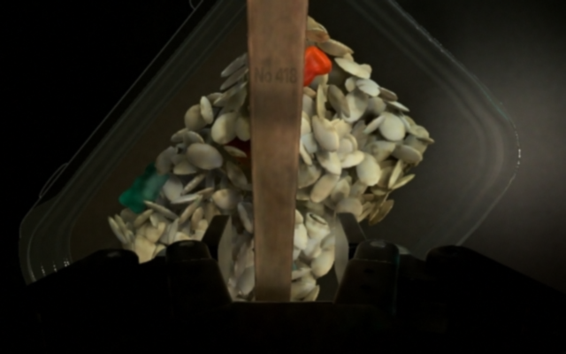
The spot at pixel (458, 314) and the wooden spoon at (281, 132) sit about 9 cm from each other.
Of the spot at pixel (541, 74) and the wooden spoon at (281, 132), the camera is closer to the wooden spoon at (281, 132).
The image puts the spot at pixel (468, 280) at a depth of 12 cm.
Comparing how far the spot at pixel (207, 150) and the spot at pixel (458, 314) are from the camera, the nearer is the spot at pixel (458, 314).
The distance separating the spot at pixel (477, 272) and the spot at pixel (541, 74) is roughly 17 cm.
The estimated depth of the spot at pixel (477, 272) from the camera is 12 cm.
The distance of the spot at pixel (468, 280) from the spot at pixel (87, 71) is about 21 cm.
From the lens, the spot at pixel (87, 71) is about 25 cm away.
